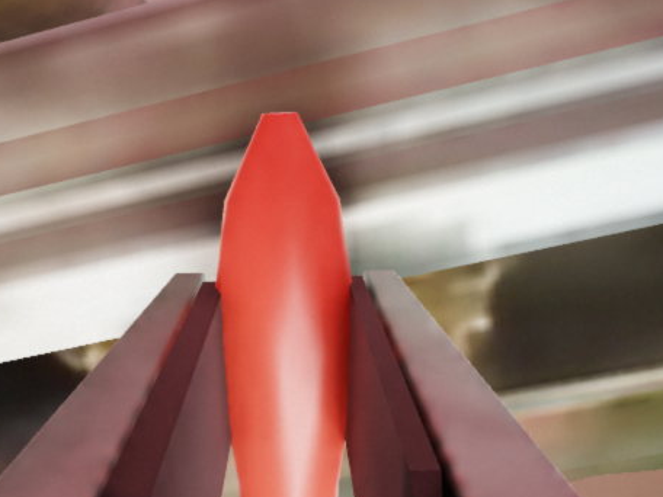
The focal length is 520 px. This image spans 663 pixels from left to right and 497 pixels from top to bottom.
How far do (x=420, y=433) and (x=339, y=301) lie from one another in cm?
2.9

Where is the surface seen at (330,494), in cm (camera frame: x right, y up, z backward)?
(0.0, -3.5, -7.2)

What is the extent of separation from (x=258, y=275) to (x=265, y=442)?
0.93 inches

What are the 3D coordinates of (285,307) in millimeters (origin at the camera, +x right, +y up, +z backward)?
(-6, -7, -62)

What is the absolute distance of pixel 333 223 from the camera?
62 millimetres

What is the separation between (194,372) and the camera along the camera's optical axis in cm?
4.5

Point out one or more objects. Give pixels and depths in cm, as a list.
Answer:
- red handled paint brush (290, 410): 6.6 cm

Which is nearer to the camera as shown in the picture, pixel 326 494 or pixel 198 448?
pixel 198 448

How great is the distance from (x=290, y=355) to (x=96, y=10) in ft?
0.496

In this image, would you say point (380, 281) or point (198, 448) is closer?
point (198, 448)

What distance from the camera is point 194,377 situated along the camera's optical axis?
45 millimetres

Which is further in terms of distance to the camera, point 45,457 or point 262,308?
point 262,308

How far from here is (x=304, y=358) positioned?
2.51 inches

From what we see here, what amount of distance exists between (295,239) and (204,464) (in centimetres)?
2.6

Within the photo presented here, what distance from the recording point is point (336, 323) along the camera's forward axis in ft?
0.210

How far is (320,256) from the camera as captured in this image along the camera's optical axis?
62 millimetres

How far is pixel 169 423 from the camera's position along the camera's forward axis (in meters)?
0.037

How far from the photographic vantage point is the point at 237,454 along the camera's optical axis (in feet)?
0.229
